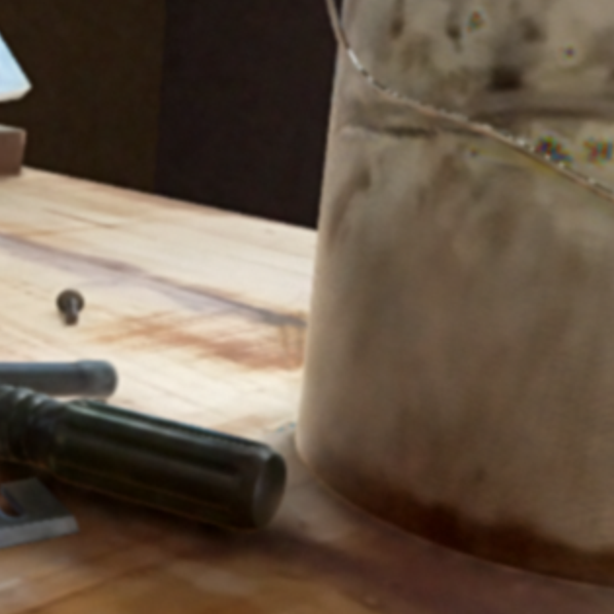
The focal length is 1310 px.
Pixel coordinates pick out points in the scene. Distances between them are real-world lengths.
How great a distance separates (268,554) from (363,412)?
0.056m

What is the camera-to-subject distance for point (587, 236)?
1.135 feet

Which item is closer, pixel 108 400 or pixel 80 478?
pixel 80 478

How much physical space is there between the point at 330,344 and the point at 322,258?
1.14 inches

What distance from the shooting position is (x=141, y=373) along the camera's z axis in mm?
512

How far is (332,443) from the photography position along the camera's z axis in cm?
40.9

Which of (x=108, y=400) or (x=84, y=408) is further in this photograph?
(x=108, y=400)

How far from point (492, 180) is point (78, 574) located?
0.149 m

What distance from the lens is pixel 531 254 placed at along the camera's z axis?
13.86 inches

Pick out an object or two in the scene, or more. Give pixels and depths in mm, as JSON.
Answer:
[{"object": "dirty white bucket", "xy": [511, 248], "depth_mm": 354}]

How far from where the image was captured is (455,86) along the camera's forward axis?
35.8 cm

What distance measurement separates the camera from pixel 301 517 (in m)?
0.388

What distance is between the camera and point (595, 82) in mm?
339

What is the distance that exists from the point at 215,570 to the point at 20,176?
68.5cm

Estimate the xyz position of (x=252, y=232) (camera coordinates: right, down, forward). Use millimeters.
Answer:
(-35, -47, 832)

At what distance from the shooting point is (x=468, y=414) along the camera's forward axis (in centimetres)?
36.7

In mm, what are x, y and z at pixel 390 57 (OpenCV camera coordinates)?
(24, -72, 377)
